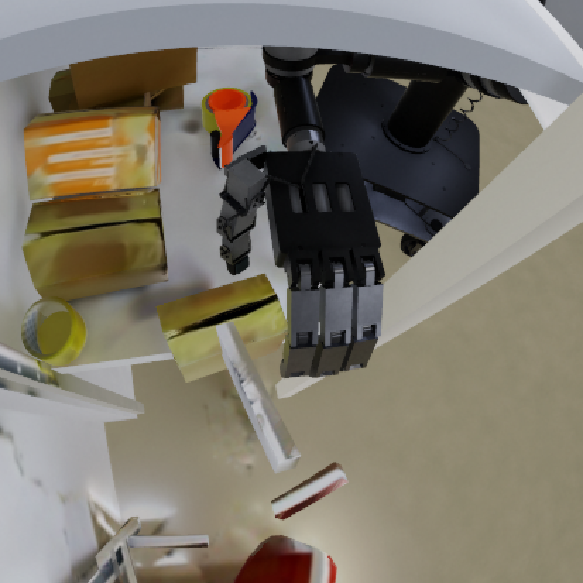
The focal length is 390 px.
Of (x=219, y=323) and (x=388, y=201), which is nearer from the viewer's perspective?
(x=219, y=323)

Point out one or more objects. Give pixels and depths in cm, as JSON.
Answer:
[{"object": "yellow tape roll", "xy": [48, 329], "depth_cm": 50.6}]

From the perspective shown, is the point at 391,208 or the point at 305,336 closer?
the point at 305,336

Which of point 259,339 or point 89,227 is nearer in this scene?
point 259,339

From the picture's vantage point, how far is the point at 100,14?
3.67 inches

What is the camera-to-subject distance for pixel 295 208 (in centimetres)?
37.6

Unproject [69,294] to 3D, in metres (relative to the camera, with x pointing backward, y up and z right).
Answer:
(-0.511, 0.002, -0.327)

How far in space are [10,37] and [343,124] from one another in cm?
122.4

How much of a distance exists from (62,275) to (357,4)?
49.3 centimetres

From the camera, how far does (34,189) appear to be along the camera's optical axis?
1.579ft

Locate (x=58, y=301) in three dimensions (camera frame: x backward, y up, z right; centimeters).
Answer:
(-47.9, -0.7, -32.7)

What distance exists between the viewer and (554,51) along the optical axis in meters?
0.147

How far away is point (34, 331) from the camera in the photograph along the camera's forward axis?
48.6 cm

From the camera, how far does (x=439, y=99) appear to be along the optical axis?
0.984 m

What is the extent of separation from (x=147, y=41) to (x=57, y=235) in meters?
0.449

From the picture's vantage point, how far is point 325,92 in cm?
123.6

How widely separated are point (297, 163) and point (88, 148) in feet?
1.059

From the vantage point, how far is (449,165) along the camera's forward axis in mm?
1220
